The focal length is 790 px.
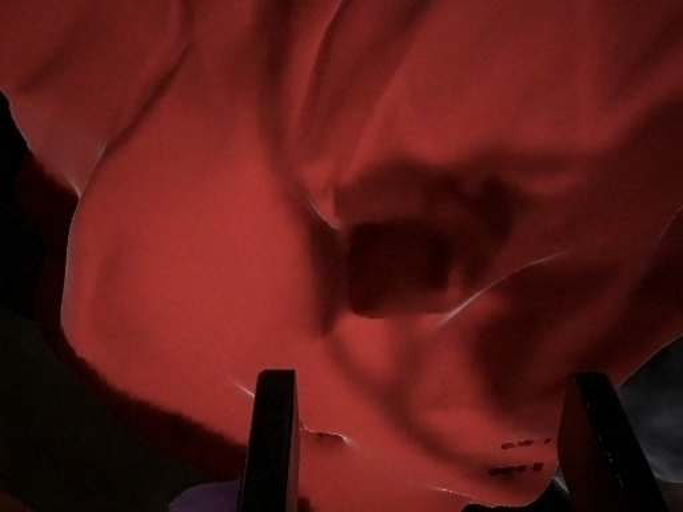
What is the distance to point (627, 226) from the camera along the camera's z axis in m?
0.183

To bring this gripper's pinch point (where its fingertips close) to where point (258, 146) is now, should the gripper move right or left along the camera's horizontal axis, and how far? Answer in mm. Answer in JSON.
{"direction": "left", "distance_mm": 37}

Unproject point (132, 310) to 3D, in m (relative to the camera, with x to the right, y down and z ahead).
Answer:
(-0.060, 0.016, 0.227)

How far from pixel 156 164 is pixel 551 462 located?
0.139 meters

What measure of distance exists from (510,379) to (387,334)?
35 millimetres

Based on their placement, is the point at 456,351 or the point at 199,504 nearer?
the point at 199,504

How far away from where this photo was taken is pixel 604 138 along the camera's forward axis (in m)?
0.163

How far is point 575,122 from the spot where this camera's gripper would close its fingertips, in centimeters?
6.5

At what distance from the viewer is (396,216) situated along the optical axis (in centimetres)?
19.4

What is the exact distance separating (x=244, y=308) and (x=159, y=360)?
3.9cm

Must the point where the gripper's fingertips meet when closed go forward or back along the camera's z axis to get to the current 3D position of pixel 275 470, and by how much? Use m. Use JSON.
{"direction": "back", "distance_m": 0.032}

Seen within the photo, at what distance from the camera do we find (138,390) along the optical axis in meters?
0.238

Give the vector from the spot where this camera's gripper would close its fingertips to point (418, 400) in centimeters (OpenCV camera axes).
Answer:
(0.4, 1.1, 5.7)

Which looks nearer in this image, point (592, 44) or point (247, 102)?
point (592, 44)

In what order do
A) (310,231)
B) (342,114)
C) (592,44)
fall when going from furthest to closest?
(310,231), (342,114), (592,44)

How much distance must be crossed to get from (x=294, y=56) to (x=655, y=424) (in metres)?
0.171

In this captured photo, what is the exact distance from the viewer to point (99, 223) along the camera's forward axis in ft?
0.659

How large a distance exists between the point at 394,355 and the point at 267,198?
0.172ft

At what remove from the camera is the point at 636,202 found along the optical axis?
178mm

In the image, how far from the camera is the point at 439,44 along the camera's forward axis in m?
0.173

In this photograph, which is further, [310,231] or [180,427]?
[180,427]

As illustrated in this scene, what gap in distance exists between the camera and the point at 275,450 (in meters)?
0.129

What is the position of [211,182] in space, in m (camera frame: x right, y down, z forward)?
(-0.033, -0.019, 0.198)

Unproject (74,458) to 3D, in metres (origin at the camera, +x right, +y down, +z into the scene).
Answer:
(-0.141, 0.107, 0.416)

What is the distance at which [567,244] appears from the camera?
0.180 meters

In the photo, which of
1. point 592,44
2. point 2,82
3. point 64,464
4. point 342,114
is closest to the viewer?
point 592,44

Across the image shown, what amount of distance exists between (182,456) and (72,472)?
0.626 ft
